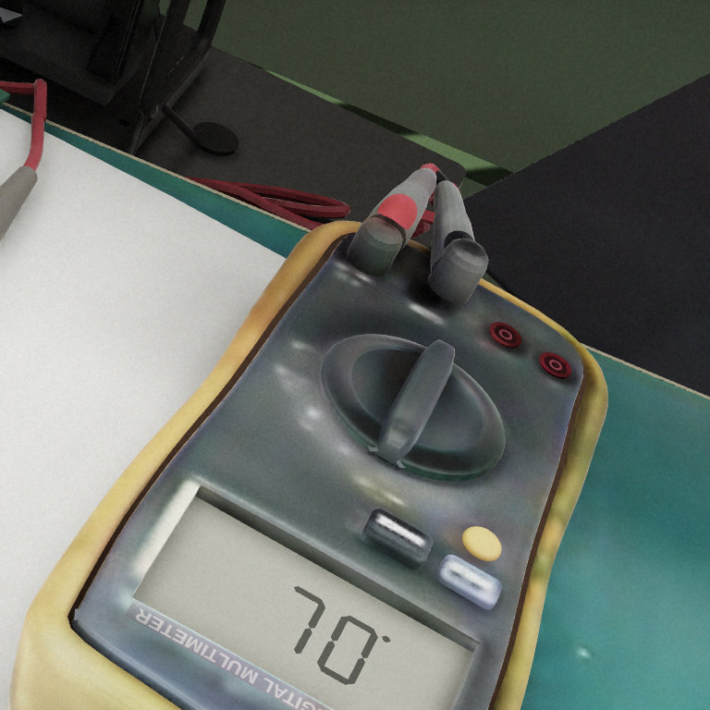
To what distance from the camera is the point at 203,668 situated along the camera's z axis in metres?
0.337

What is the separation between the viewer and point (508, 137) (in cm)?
202.9

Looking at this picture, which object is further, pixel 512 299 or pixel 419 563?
pixel 512 299

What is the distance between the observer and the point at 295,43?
2025mm

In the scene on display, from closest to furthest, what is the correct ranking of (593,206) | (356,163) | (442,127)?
1. (593,206)
2. (356,163)
3. (442,127)

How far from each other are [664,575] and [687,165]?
48.0 cm

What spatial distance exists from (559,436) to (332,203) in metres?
0.133

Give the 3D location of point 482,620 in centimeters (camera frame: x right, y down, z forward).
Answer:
(2.5, 5.2, 37.2)

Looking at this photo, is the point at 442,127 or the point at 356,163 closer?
the point at 356,163

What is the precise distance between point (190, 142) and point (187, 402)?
2.370ft

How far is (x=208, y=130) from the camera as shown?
110.5 centimetres

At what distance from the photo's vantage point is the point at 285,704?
338mm

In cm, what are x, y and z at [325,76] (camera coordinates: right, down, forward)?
(-3.1, -29.3, 199.8)

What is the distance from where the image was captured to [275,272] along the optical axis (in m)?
0.498

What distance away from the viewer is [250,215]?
52.0 centimetres

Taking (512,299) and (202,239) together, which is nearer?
(512,299)

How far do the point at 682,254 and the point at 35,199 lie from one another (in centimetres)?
43.5

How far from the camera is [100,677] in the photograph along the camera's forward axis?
32.7cm

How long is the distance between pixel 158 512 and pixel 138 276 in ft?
0.426

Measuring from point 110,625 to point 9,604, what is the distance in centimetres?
5.9

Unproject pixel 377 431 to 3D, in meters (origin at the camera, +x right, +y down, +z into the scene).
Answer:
(0.005, 0.016, 0.397)

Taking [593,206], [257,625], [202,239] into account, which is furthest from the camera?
[593,206]

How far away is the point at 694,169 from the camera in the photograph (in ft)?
3.006
